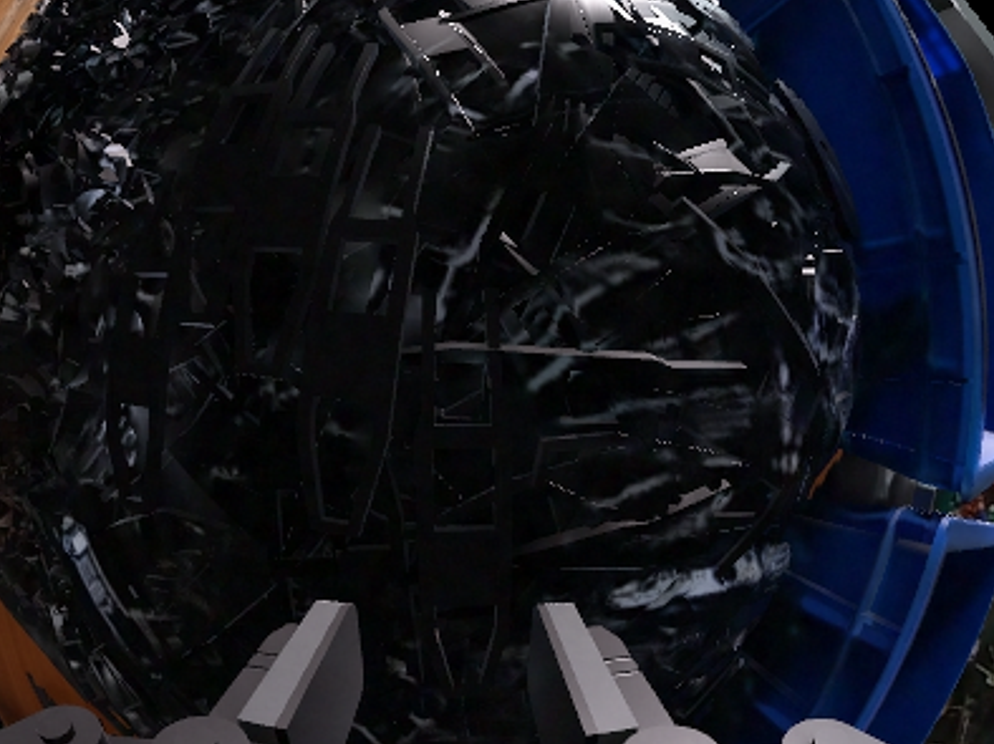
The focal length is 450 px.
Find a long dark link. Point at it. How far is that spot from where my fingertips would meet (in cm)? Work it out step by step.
Where the fingertips would meet: pixel (443, 665), depth ≈ 7.3 cm
Long dark link: pixel (467, 551), depth ≈ 10.2 cm
Ahead = object depth - fingertip depth = 10.2 - 7.3 = 2.9 cm
Right of the fingertips ≈ 0.5 cm
Down from the fingertips ≈ -1.4 cm
Total distance = sqrt(ahead^2 + right^2 + down^2) = sqrt(2.9^2 + 0.5^2 + (-1.4)^2) = 3.3 cm
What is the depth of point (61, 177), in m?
0.10
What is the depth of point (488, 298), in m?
0.10
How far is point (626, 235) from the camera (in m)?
0.10
